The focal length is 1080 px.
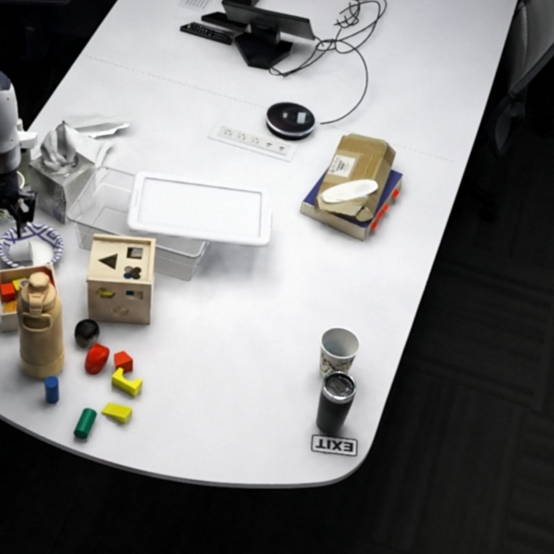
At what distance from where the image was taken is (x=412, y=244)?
2.73 meters

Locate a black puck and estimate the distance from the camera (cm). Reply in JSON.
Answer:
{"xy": [293, 114], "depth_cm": 296.8}

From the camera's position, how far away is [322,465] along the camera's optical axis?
226.7 centimetres

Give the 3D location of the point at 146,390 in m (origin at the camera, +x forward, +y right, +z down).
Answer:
(2.342, -0.282, 0.246)

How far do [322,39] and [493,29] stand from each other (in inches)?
22.62

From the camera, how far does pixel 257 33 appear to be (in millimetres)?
3146

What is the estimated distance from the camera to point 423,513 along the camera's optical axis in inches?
118.71

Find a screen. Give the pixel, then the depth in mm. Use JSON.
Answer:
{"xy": [266, 37], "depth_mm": 3150}

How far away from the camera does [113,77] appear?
3.03 m

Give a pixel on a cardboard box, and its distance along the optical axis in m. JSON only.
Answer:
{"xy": [367, 163], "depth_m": 2.770}

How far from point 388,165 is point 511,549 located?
111.6 cm

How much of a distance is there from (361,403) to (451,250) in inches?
56.83

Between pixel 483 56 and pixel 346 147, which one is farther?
pixel 483 56

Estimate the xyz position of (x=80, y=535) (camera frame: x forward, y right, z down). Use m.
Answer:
(2.856, -0.517, 0.681)

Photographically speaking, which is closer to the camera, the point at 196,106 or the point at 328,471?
the point at 328,471

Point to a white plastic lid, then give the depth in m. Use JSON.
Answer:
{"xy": [182, 196], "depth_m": 2.578}

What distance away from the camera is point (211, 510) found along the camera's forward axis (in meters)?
2.95

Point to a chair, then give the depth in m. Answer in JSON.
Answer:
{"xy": [533, 49], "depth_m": 3.396}

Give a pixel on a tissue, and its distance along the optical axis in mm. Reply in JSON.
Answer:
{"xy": [63, 144], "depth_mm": 2595}

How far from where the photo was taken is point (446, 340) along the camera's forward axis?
344.4 centimetres

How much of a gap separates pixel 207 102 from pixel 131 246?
717mm

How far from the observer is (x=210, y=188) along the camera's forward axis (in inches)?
102.83
